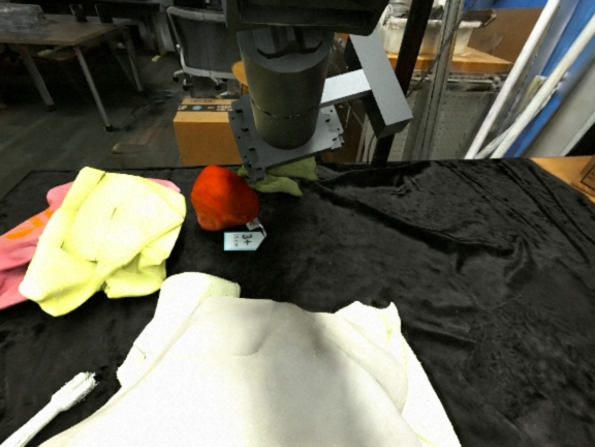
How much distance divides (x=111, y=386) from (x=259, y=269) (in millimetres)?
173

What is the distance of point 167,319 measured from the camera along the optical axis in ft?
0.750

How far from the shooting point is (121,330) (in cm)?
28.2

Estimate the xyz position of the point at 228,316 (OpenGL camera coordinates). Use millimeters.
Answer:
(-50, -68, -211)

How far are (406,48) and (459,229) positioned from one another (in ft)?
0.888

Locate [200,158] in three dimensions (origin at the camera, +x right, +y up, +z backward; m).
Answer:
(-0.309, 0.207, -0.923)

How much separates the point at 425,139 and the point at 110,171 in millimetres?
989

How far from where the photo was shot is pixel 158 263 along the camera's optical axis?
298 mm

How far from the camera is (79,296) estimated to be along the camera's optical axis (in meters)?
0.263

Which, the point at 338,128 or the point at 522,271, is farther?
the point at 522,271

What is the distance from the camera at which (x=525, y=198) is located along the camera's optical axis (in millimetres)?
496

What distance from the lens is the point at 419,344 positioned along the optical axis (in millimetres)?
286

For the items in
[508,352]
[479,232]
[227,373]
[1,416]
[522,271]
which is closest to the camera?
[227,373]

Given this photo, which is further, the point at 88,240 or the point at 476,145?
the point at 476,145

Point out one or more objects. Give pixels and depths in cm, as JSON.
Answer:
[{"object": "pale yellow cloth", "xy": [120, 247], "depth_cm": 28.8}, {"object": "plush vegetable", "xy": [214, 191], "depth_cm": 31.8}, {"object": "white rope", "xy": [76, 387], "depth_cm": 23.1}]

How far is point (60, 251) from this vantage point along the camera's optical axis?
10.55 inches

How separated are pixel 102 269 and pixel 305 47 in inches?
10.40

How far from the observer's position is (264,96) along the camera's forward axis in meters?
0.189
